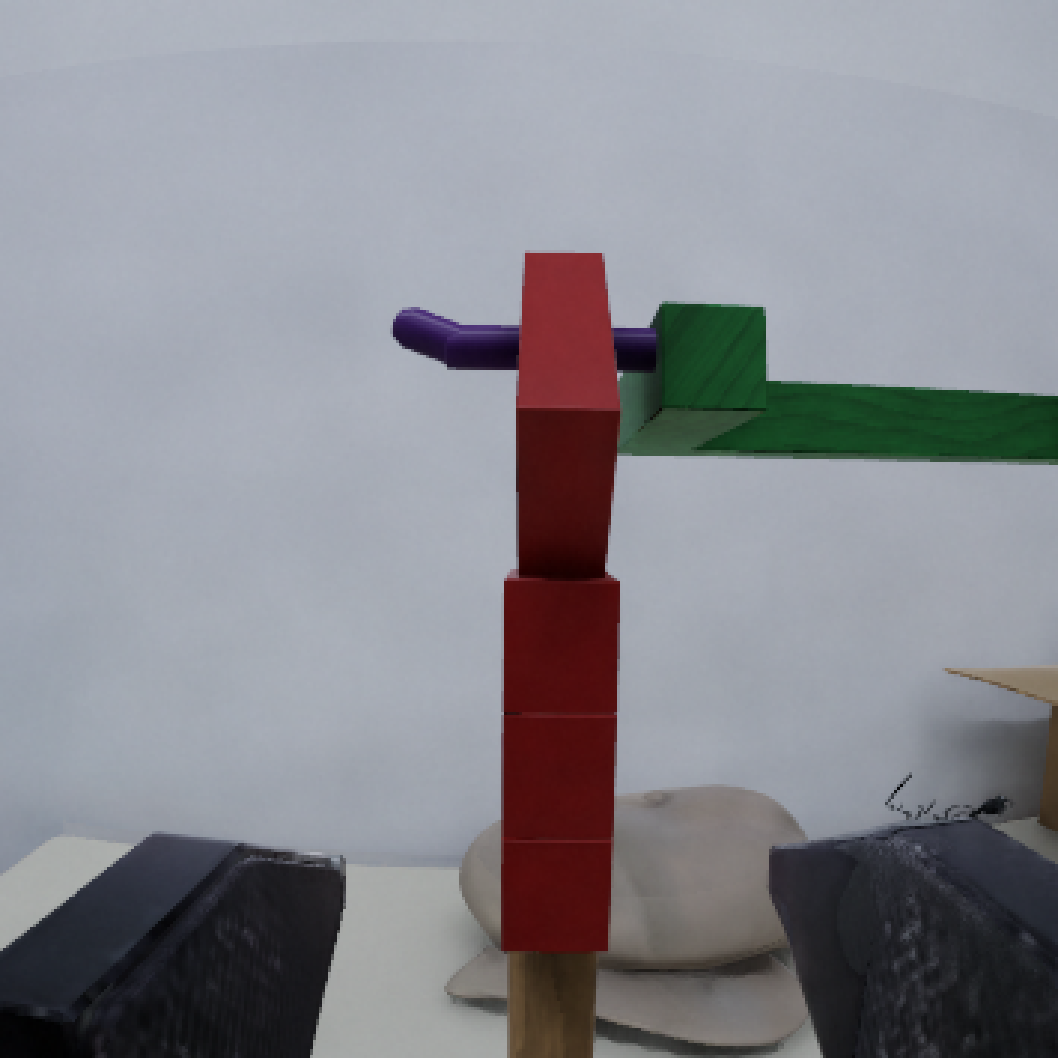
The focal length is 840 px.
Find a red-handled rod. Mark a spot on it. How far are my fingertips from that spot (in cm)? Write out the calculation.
Where the fingertips would meet: pixel (562, 878), depth ≈ 7.9 cm
Red-handled rod: pixel (561, 794), depth ≈ 9.9 cm
Forward = object depth − fingertip depth = 9.9 − 7.9 = 2.0 cm
Right of the fingertips ≈ 0.0 cm
Down from the fingertips ≈ -0.2 cm
Distance = √(forward² + right² + down²) = √(2.0² + 0.0² + (-0.2)²) = 2.0 cm
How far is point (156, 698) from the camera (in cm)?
63.2
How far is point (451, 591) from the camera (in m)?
0.65
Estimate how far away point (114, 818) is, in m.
0.62
